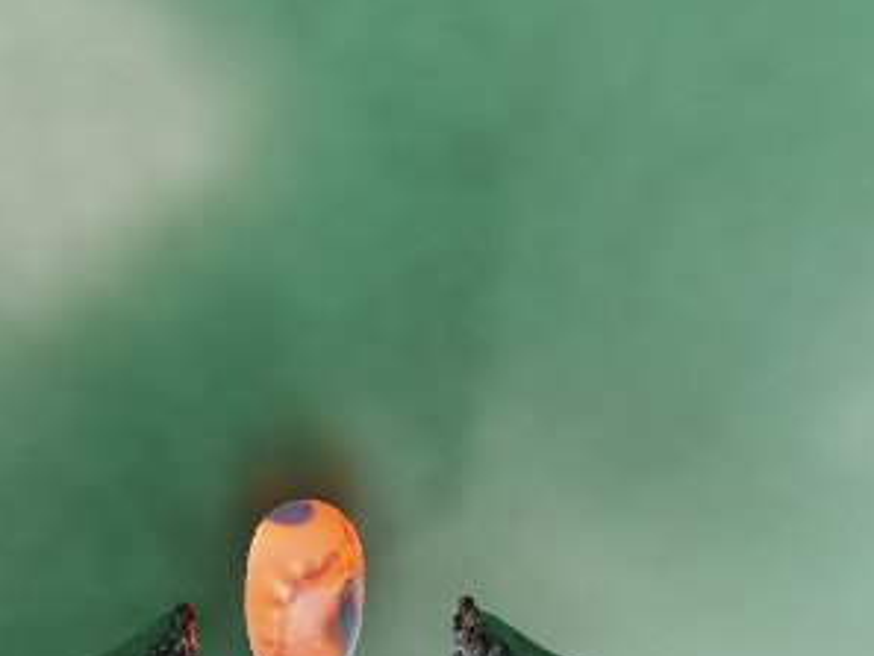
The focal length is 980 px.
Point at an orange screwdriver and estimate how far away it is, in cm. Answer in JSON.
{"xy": [298, 578], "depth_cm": 17.0}
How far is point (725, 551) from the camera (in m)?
0.199
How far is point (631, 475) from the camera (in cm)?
18.2
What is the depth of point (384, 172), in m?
0.138
